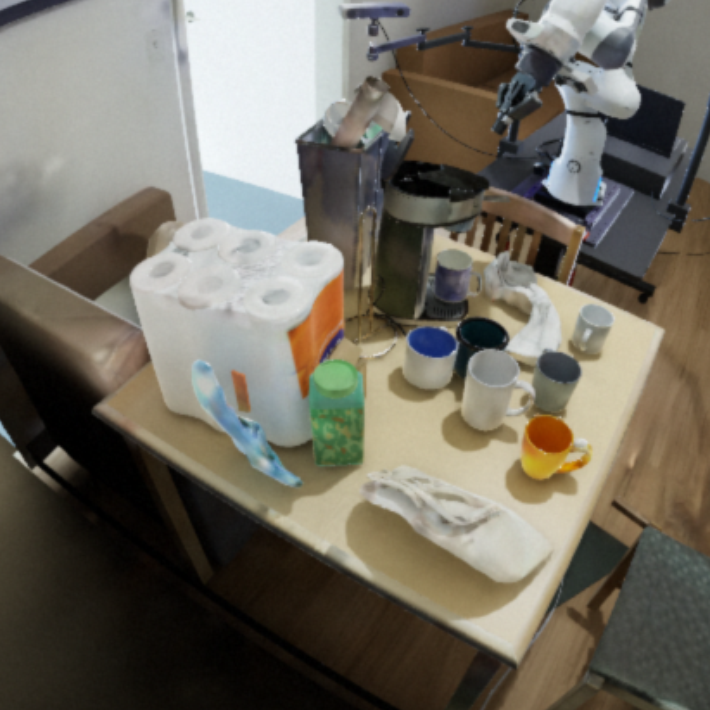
range the grey mug at (557,394) to the blue patterned mug at (446,280) (centimeters) = 35.4
the blue patterned mug at (446,280)/the coffee machine at (408,208) closer to camera = coffee machine
estimated 3D distance, the tall white mug at (500,377) to the coffee machine at (408,208) (centimeters) = 35.4
